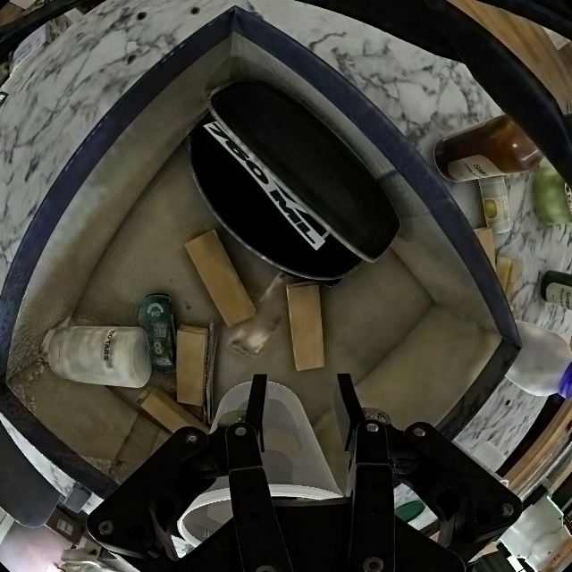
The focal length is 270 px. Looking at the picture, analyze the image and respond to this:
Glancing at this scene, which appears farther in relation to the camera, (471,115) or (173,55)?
(471,115)

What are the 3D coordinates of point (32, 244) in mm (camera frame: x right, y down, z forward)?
(-139, -23, 103)

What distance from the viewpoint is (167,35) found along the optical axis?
6.74 inches

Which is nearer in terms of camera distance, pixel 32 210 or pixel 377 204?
pixel 377 204

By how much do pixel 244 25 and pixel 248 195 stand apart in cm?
11.4

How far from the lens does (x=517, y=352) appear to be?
13.9cm

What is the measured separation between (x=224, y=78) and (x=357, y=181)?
126mm

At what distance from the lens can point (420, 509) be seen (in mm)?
354

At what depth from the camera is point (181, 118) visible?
0.519 feet

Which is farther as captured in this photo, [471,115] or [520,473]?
[520,473]

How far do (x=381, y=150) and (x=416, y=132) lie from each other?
0.148 metres

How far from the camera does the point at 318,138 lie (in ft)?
0.438

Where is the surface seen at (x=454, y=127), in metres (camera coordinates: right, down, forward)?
(0.180, -0.170, 0.220)

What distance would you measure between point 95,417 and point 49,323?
0.097 metres

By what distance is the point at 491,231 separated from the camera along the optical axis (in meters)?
0.229

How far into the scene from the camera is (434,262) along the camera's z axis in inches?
7.02

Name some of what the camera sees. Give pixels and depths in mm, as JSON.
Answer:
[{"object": "dark green cylinder", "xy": [165, 360], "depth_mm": 218}, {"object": "white pill bottle", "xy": [81, 351], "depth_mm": 177}, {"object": "wooden block", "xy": [218, 274], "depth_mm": 209}]

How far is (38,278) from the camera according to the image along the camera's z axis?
5.10 inches
